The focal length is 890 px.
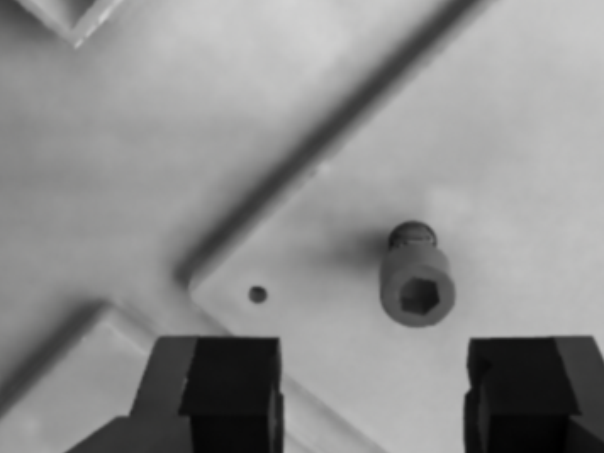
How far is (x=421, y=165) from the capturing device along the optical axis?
158mm

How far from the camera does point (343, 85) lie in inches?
6.33

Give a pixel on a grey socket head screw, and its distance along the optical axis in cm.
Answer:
(406,267), 14.6 cm

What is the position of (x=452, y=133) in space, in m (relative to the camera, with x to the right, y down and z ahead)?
(0.026, -0.016, 0.155)

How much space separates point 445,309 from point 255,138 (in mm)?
48

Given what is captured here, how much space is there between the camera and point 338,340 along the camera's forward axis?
6.93 inches

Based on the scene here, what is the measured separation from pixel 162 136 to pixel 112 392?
0.055 m

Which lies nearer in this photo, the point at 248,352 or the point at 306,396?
the point at 248,352

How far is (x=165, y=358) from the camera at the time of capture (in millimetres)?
101

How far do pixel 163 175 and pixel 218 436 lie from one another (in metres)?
0.085

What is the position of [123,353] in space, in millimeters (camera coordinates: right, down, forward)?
(-36, 26, 180)

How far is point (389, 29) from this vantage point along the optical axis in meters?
0.156

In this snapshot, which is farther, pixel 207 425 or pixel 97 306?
pixel 97 306

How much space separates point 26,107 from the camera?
0.545 ft

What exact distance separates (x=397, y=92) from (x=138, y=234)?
60 mm

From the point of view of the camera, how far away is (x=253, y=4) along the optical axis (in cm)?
15.5

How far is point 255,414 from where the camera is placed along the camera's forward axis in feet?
0.302

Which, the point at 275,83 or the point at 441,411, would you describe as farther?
the point at 441,411
